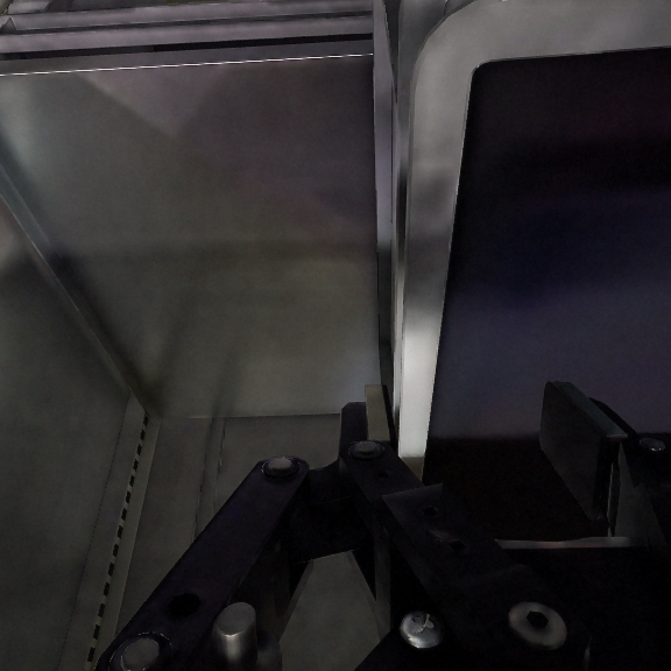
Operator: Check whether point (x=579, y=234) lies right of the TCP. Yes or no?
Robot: Yes.
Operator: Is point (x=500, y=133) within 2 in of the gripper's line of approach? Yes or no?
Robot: No.
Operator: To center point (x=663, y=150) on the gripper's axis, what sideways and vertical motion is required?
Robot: Right: 2.4 in; up: 3.0 in.
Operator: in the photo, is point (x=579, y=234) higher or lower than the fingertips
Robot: Higher.
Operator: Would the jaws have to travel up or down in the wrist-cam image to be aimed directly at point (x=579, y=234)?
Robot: Up.
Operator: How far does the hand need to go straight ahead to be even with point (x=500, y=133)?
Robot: About 0.8 in.
